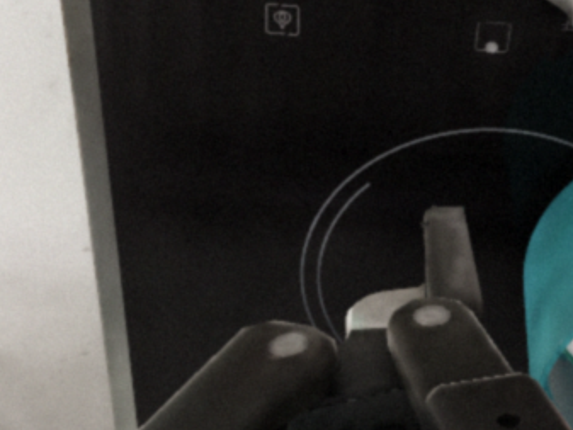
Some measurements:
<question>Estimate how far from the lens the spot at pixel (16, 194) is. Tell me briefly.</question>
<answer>It's roughly 14.6 in from the lens.</answer>
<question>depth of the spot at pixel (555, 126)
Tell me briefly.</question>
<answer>The camera is 12.5 in from the spot at pixel (555, 126).</answer>
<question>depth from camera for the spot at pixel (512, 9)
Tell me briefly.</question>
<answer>Approximately 11.6 in.</answer>
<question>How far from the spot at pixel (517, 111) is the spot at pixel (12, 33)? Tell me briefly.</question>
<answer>I'd say 6.8 in.</answer>
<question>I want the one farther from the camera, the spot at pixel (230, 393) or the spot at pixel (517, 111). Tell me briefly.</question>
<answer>The spot at pixel (517, 111) is deeper.</answer>
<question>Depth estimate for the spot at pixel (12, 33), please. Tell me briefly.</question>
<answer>Depth: 13.0 in.</answer>
